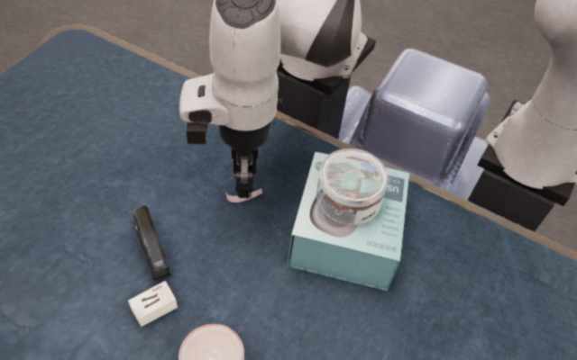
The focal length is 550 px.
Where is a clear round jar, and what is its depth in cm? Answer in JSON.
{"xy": [355, 217], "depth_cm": 81.5}
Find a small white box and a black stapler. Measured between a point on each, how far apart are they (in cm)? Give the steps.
Small white box: at (146, 301), depth ≈ 80.6 cm
Black stapler: at (150, 252), depth ≈ 84.1 cm
Difference across the image ≈ 6.9 cm
Depth difference = 84.1 - 80.6 = 3.5 cm
Total distance = sqrt(difference across the image^2 + depth difference^2) = sqrt(6.9^2 + 3.5^2) = 7.7 cm
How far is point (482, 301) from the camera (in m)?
0.874
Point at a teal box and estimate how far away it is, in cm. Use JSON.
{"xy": [313, 241], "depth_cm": 82.3}
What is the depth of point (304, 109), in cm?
122.0
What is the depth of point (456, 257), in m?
0.923
